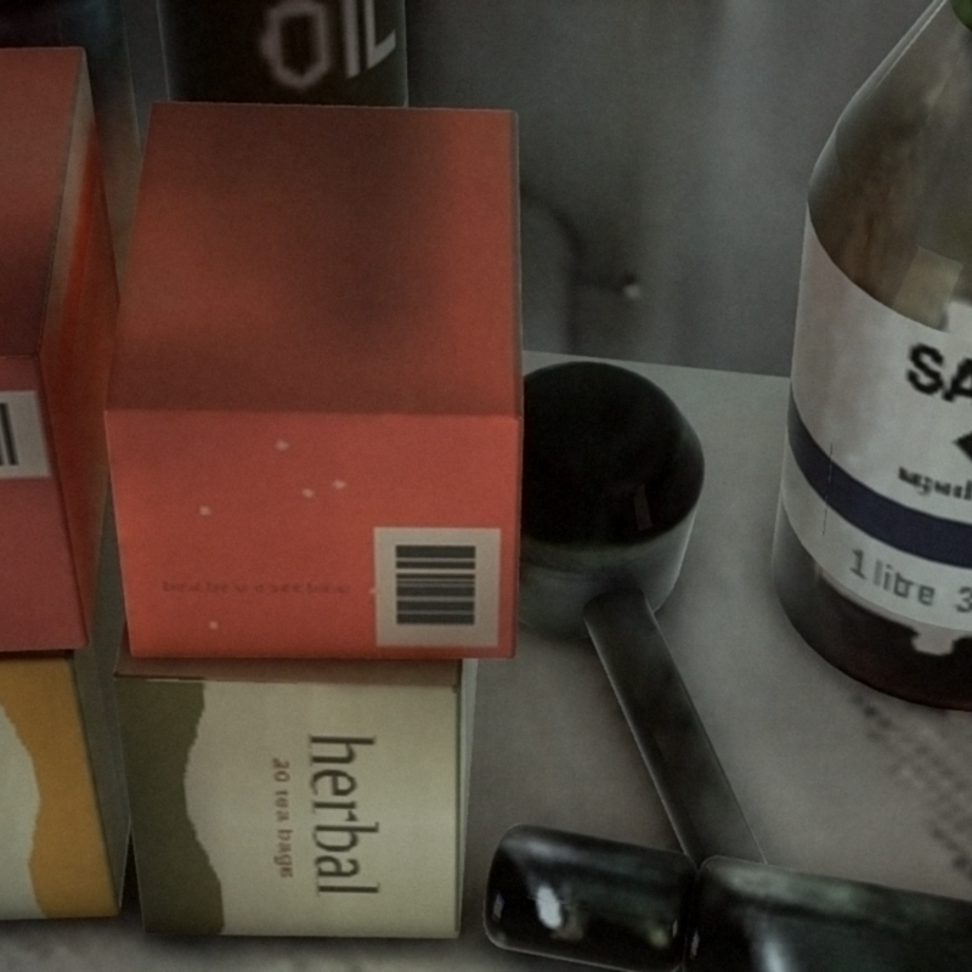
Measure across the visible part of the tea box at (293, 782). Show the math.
Real span ≈ 7.1 cm
Endpoints: (124, 771), (468, 794)
Span in the image = sqrt((468 - 124)^2 + (794 - 771)^2) = 345 px
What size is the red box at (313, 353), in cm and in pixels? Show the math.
Real span ≈ 11.8 cm
Endpoints: (312, 657), (315, 106)
Span in the image = sqrt((315 - 312)^2 + (657 - 106)^2) = 551 px
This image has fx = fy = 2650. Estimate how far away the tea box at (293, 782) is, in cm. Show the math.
Depth = focal length * real span / span in the image = 2650 * 7.1 / 345 = 54.5 cm
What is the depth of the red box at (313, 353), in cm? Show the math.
Depth = focal length * real span / span in the image = 2650 * 11.8 / 551 = 56.8 cm
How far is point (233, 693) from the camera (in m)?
0.534
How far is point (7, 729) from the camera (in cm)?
54.6
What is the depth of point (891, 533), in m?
0.616
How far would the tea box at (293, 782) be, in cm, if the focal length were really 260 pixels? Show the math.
Depth = focal length * real span / span in the image = 260 * 7.1 / 345 = 5.4 cm
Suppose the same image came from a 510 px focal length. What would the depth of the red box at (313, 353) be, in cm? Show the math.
Depth = focal length * real span / span in the image = 510 * 11.8 / 551 = 10.9 cm
